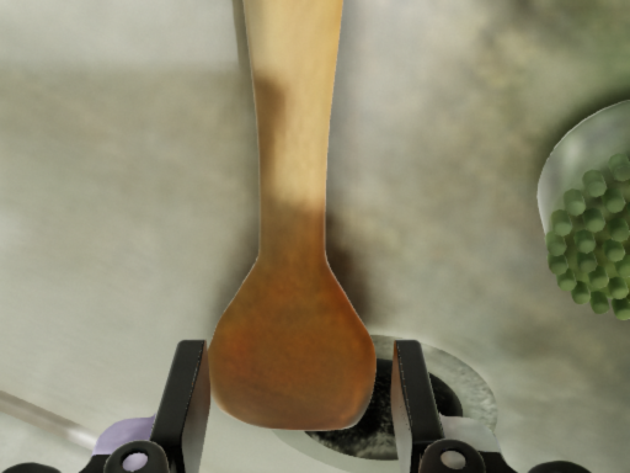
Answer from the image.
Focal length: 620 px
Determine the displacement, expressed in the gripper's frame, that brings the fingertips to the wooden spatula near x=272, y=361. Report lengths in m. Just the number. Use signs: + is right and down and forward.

-0.014, 0.060, 0.078

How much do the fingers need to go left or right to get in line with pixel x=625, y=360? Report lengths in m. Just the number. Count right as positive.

0.134

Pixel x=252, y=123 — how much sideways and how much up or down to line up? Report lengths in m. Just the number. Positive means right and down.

-0.017, -0.047

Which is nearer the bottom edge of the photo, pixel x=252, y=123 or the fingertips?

The fingertips

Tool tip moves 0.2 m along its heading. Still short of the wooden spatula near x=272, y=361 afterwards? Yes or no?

No

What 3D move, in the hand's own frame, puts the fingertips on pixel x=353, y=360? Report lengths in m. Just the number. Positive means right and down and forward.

0.020, 0.055, 0.072

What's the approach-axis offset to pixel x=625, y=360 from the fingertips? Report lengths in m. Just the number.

0.074

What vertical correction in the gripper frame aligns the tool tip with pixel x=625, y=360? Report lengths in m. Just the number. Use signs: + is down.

0.056

